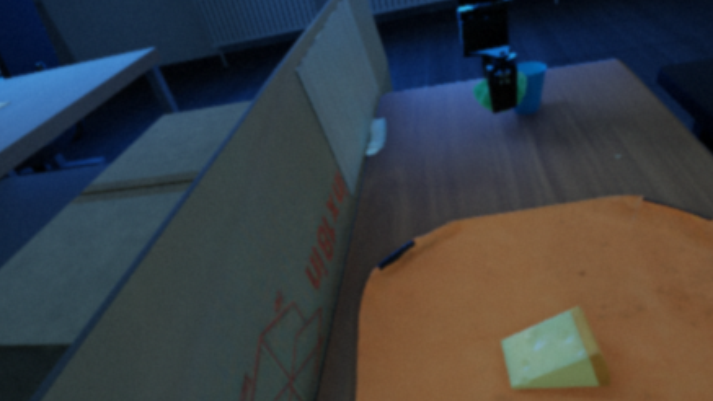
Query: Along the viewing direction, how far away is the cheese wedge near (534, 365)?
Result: Depth: 10.7 inches.
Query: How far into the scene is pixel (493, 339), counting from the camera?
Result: It's 12.1 inches away.
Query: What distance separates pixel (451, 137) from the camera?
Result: 22.1 inches.
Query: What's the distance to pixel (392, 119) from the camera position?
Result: Pixel (392, 119) sits about 25.2 inches away.
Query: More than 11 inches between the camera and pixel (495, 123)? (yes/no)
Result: yes
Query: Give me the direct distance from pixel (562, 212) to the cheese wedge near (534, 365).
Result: About 6.8 inches.
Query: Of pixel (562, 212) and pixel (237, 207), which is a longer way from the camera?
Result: That would be pixel (562, 212).
